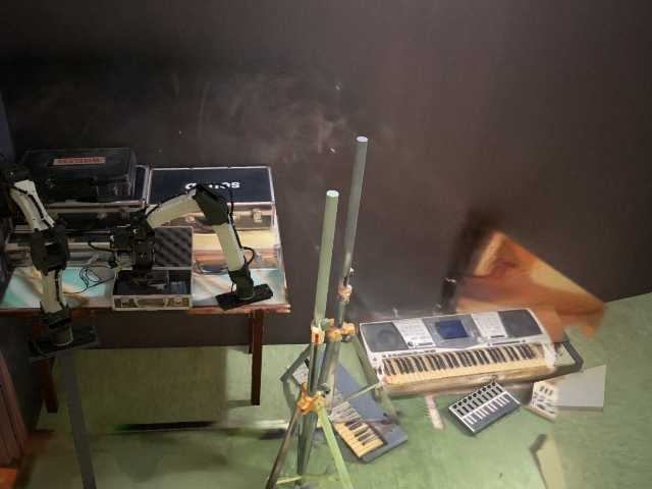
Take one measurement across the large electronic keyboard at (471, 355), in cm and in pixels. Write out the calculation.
Actual size ≈ 37.5 cm
Edges: (467, 313), (474, 386)
Size in the image = sqrt((474 - 467)^2 + (386 - 313)^2) = 73 px
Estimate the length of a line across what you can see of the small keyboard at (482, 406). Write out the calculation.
Actual size ≈ 16.5 cm
Edges: (474, 392), (493, 423)
Size in the image = sqrt((493 - 474)^2 + (423 - 392)^2) = 36 px
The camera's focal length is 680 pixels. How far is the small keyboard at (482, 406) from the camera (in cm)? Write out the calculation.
Depth = focal length * actual size / size in the image = 680 * 16.5 / 36 = 311.7 cm
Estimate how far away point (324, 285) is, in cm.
203.4
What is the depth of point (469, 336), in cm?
330.2
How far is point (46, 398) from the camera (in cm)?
282.2
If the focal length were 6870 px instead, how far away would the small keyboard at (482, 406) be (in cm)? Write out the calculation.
Depth = focal length * actual size / size in the image = 6870 * 16.5 / 36 = 3148.8 cm
